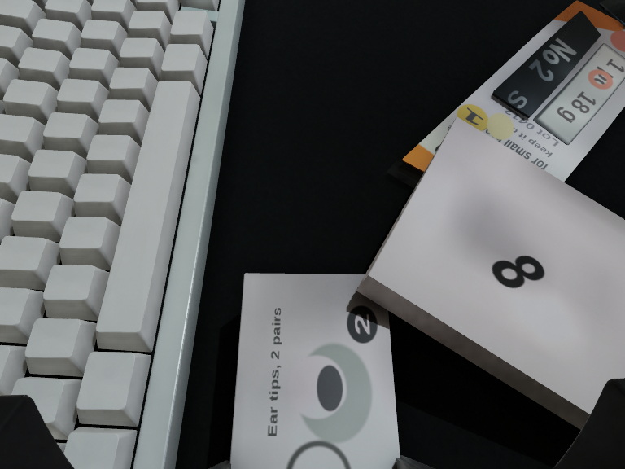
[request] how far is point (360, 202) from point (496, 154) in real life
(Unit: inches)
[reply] 2.3
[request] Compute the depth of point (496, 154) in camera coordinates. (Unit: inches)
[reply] 7.8
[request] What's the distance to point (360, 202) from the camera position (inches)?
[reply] 8.7
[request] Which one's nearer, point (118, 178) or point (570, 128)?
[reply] point (118, 178)
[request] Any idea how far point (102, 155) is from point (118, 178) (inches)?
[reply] 0.5
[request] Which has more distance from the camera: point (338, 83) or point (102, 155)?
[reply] point (338, 83)
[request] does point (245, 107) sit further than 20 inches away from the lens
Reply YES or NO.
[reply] NO
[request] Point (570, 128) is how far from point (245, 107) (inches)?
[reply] 6.1
